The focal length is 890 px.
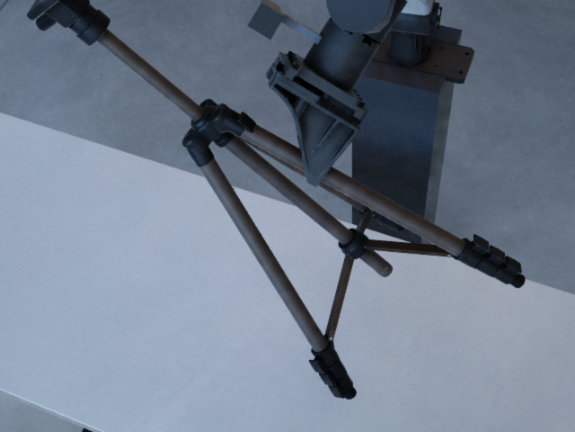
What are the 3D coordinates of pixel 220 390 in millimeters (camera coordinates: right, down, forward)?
(-90, 233, 1195)

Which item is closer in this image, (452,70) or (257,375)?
(257,375)

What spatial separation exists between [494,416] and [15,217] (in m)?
0.761

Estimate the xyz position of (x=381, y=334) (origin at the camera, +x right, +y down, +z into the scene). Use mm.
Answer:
(129, 162, 1225)

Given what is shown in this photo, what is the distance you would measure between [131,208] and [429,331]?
48.6 centimetres

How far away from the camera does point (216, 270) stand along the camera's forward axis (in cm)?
129.6

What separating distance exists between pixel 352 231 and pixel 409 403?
28.3 centimetres

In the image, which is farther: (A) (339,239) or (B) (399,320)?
(B) (399,320)

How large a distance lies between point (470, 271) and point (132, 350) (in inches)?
19.19

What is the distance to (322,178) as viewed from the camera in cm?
91.6

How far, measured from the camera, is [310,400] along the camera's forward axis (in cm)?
118.0

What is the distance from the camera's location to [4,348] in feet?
4.096

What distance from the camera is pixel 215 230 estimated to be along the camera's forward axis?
1334 mm

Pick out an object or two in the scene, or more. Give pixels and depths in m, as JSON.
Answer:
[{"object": "tripod", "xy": [371, 205], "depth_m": 0.935}]

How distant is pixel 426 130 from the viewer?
4.749 feet

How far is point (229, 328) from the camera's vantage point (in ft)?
4.084

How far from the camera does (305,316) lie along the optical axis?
1014mm

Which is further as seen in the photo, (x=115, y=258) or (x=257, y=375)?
(x=115, y=258)
